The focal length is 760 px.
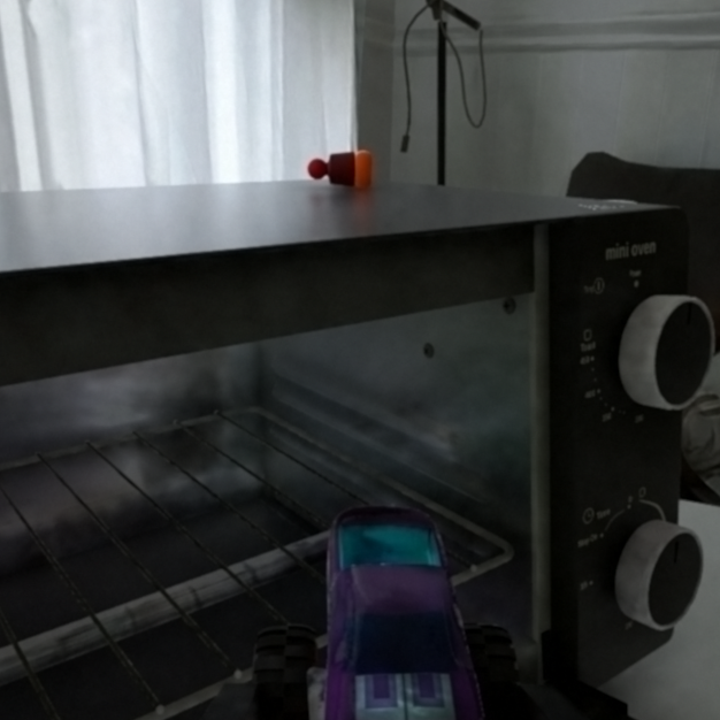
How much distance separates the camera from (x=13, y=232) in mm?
207

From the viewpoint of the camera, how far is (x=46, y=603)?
34.1 centimetres

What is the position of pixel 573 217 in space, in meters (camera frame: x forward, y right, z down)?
(0.260, 0.071, -0.047)

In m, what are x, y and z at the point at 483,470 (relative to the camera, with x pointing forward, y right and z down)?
(0.300, 0.049, 0.044)

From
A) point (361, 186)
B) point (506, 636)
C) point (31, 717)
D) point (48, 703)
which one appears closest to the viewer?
point (506, 636)

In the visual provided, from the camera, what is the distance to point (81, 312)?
0.172 meters

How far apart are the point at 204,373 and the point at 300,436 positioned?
6.5cm

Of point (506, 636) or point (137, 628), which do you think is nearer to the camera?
point (506, 636)

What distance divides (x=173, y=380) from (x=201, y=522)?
0.081 m

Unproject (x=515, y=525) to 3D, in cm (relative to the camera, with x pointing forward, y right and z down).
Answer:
(29.1, 6.0, 6.3)

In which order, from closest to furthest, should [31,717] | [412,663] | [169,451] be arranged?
[412,663]
[31,717]
[169,451]

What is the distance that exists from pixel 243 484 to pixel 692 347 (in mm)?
258

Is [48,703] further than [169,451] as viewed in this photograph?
No

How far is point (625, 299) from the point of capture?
28.1 centimetres

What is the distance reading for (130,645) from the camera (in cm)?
31.3

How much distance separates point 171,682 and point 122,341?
17.6 cm

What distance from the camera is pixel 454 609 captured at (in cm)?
13.2

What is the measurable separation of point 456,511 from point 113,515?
7.32 inches

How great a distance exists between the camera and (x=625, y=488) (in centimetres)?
29.6

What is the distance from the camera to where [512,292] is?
0.851ft

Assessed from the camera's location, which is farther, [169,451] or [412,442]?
[169,451]

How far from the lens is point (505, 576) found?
30.0cm

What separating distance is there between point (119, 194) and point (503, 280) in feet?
0.550
